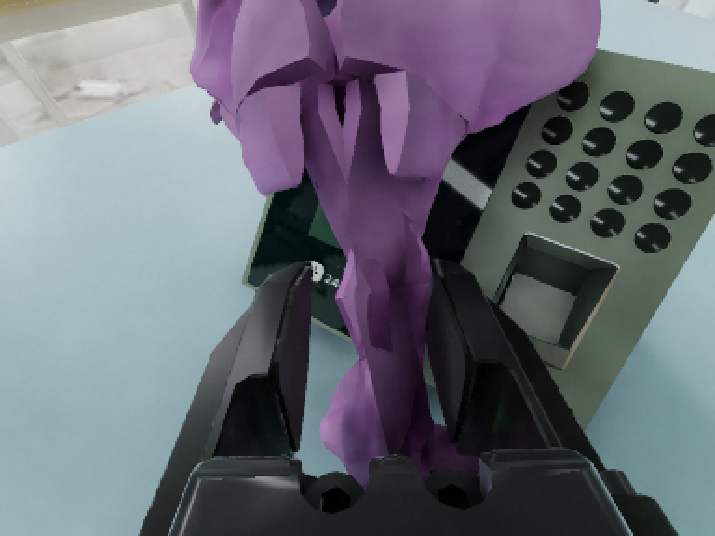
Q1. From where this photo was taken, how far away is the point at 194,54? No need to be exact.
A1. Approximately 5 inches.

Q2. What's the distance to the point at 689,116 from the camera position? No need to be exact.
A2. Approximately 4 inches.

Q3. What's the distance to the point at 626,214 from the camera position? No need to be exact.
A3. Approximately 4 inches.

Q4. what's the gap in depth from the point at 302,531 to the point at 222,114
No need to be exact.
A4. Approximately 4 inches.

Q5. Estimate the distance between the camera and the point at 362,129. No need to be exact.
A5. Approximately 3 inches.

